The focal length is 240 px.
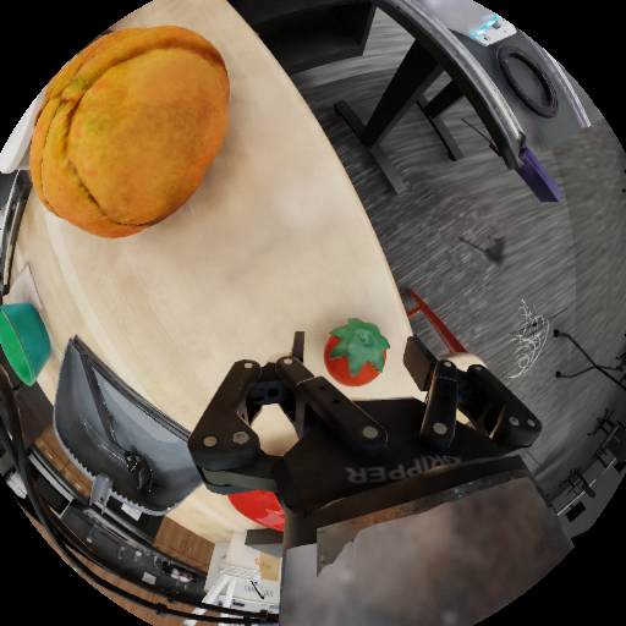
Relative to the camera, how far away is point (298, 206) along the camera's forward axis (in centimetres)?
14.9

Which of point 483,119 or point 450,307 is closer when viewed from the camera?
point 483,119

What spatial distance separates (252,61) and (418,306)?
39.93 inches

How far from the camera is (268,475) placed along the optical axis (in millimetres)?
63

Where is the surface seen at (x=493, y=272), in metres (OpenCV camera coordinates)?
(1.064, -0.242, 1.139)

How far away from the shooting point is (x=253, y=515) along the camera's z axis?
0.253m

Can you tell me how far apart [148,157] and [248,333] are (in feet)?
0.456

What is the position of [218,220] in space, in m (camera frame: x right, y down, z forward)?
(-0.066, -0.065, 0.152)

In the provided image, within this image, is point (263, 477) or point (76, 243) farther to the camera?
point (76, 243)

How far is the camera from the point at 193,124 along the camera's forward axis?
2.87 inches

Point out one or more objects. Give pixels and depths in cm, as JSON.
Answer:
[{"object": "green bowl", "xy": [39, 338], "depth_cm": 16.7}, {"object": "orange pumpkin", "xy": [169, 119], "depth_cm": 6.1}]

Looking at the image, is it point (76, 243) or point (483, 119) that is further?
point (483, 119)

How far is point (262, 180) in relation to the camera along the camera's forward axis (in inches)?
5.63

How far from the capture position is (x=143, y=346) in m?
0.187

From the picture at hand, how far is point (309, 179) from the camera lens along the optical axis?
5.63 inches

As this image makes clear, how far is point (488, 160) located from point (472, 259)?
2.009 ft

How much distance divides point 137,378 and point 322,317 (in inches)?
7.99

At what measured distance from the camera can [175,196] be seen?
0.335 ft
